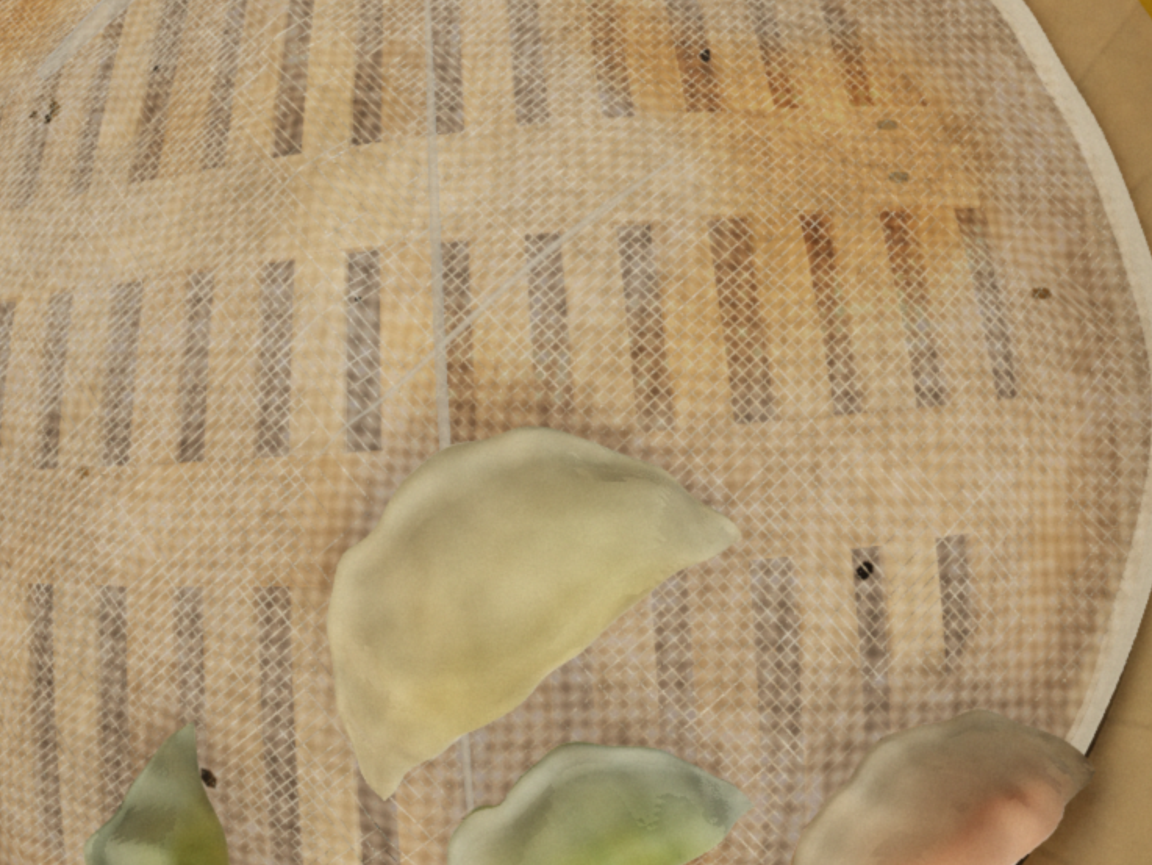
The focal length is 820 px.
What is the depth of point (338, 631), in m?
0.10
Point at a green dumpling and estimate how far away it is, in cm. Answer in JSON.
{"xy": [153, 843], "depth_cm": 8.4}
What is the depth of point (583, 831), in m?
0.08
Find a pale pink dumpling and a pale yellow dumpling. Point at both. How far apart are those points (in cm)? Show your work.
Pale pink dumpling: pixel (933, 851), depth ≈ 7.3 cm
Pale yellow dumpling: pixel (424, 601), depth ≈ 8.6 cm
Gap across the image ≈ 6.4 cm
Depth gap = 8.6 − 7.3 = 1.3 cm
Distance = √(gap across the image² + depth gap²) = √(6.4² + 1.3²) = 6.5 cm
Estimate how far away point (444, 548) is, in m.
0.09
